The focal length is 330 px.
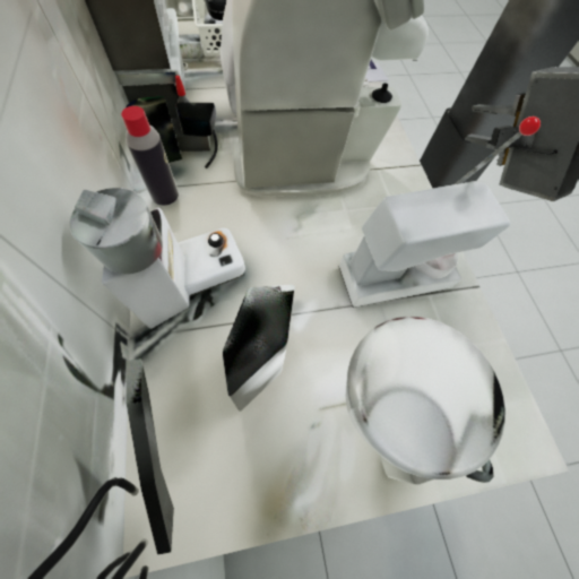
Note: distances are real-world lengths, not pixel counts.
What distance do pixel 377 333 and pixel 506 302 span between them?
1.594m

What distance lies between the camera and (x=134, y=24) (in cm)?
55.9

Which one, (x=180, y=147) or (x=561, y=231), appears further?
(x=561, y=231)

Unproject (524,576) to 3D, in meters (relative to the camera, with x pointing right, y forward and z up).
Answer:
(0.808, 1.129, -0.987)

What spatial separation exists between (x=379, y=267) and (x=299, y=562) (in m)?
1.162

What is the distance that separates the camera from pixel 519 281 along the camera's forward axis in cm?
166.3

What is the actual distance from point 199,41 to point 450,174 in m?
0.845

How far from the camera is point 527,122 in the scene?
37.4 cm

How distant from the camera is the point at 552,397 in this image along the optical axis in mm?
1410

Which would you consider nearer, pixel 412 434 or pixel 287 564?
pixel 412 434

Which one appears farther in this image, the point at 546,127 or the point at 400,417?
the point at 546,127

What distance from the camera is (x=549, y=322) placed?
5.146 feet

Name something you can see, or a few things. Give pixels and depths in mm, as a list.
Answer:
- large grey machine (290, 46): 420 mm
- small light-grey machine (409, 256): 425 mm
- dark bottle (137, 130): 496 mm
- small white machine (145, 288): 432 mm

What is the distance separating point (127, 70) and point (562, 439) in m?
1.892

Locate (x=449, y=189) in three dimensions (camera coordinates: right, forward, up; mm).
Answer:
(210, 431, 131)

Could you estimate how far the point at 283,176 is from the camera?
0.619 meters

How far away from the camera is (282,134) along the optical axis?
0.534 m

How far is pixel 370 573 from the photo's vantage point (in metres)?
1.105
